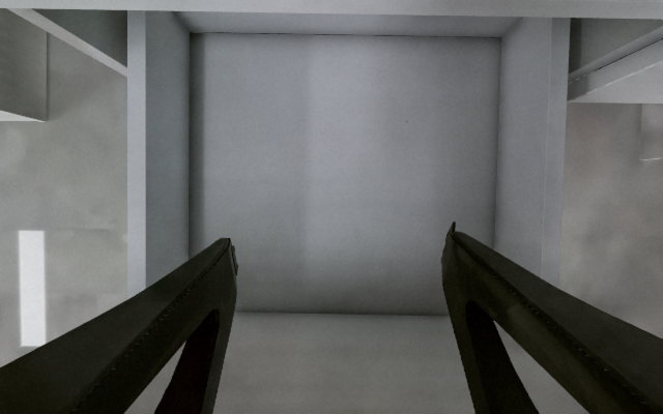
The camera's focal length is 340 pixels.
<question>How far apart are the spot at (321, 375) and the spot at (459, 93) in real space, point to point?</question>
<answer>29.5 cm</answer>
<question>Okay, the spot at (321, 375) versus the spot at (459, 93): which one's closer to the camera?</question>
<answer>The spot at (321, 375)</answer>
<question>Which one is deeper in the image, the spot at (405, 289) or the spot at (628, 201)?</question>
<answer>The spot at (628, 201)</answer>
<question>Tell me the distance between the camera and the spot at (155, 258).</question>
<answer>29.5 cm</answer>
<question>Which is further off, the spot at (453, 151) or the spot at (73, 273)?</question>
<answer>The spot at (73, 273)</answer>
